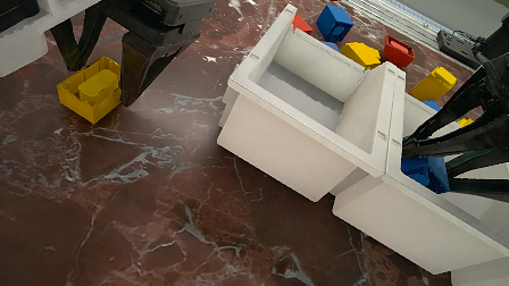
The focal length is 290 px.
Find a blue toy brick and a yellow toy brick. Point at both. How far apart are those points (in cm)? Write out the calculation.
Blue toy brick: pixel (334, 22), depth ≈ 40.1 cm
Yellow toy brick: pixel (92, 94), depth ≈ 21.5 cm
Offset across the image ≈ 27.4 cm
Depth offset = 40.1 − 21.5 = 18.6 cm
Distance = √(offset across the image² + depth offset²) = √(27.4² + 18.6²) = 33.1 cm
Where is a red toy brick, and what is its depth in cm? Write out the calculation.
Location: (399, 49)
Opposite edges: (384, 45), (412, 60)
Apparent size = √((412 − 384)² + (60 − 45)²) = 32 px
True size ≈ 4.9 cm
Distance from the camera = focal length × true size / apparent size = 290 × 4.9 / 32 = 44.4 cm
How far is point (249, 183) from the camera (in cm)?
24.3
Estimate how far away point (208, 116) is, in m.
0.269
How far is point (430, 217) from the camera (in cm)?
20.6
